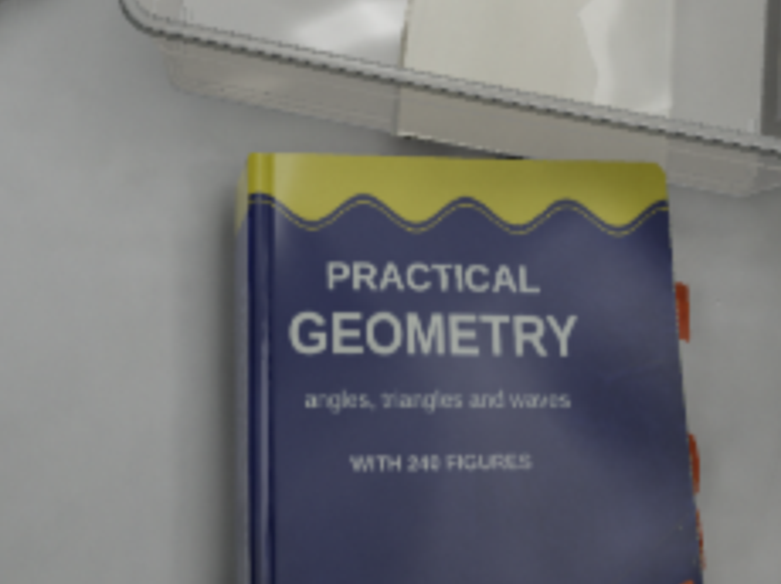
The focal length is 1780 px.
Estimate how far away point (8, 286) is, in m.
0.757
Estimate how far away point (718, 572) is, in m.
0.764
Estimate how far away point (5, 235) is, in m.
0.764
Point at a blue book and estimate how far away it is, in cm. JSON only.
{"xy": [524, 487], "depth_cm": 71.7}
